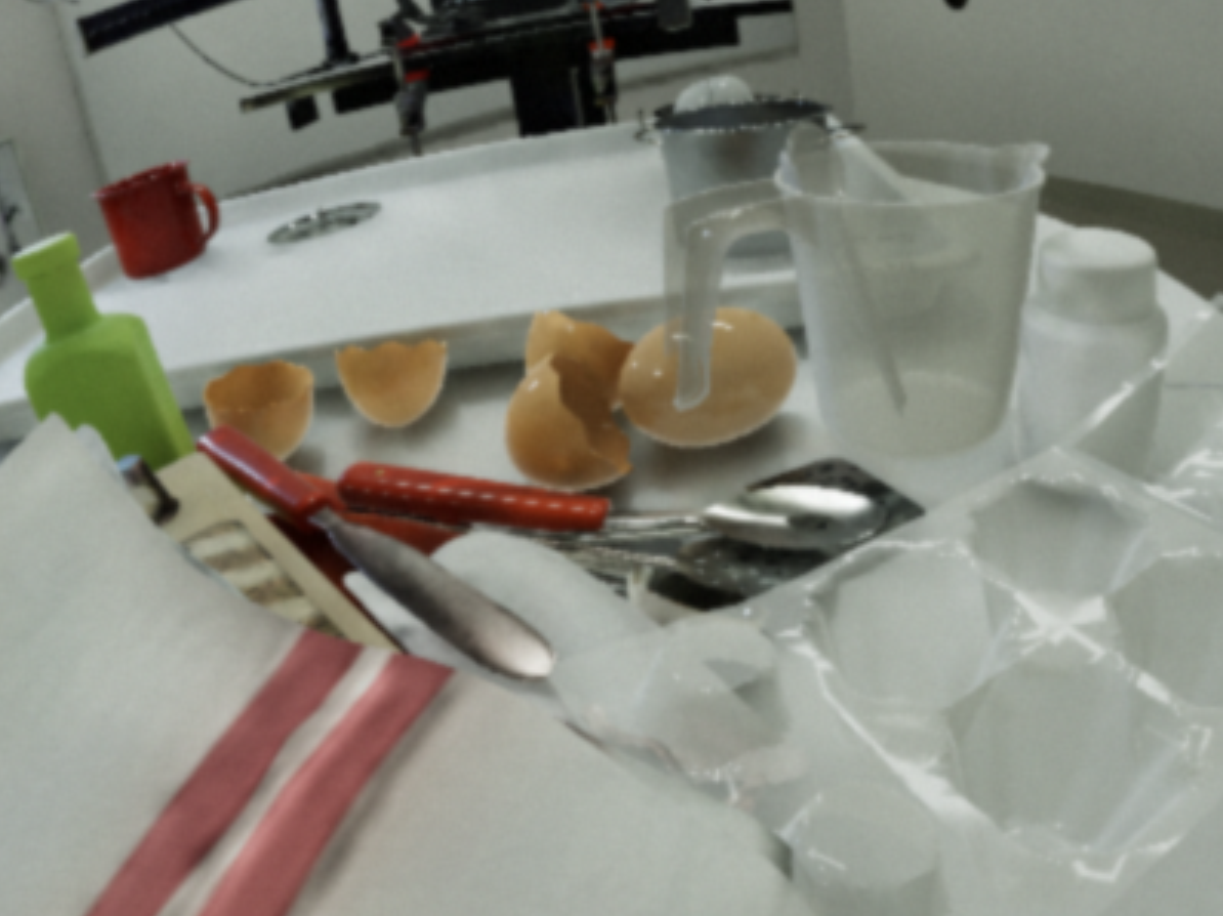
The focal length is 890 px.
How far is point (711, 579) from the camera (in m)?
0.222
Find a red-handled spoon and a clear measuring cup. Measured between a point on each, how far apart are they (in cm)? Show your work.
Red-handled spoon: pixel (751, 517), depth ≈ 25.1 cm
Clear measuring cup: pixel (883, 281), depth ≈ 23.4 cm
Gap in the image plane ≈ 7.4 cm
Depth gap = 25.1 − 23.4 = 1.7 cm
Distance = √(gap in the image plane² + depth gap²) = √(7.4² + 1.7²) = 7.6 cm
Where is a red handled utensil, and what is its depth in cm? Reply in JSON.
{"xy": [462, 628], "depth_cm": 19.5}
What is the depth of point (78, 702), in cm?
10.7
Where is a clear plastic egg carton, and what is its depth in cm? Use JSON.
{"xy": [1199, 634], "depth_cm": 15.7}
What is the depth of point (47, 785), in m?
0.097
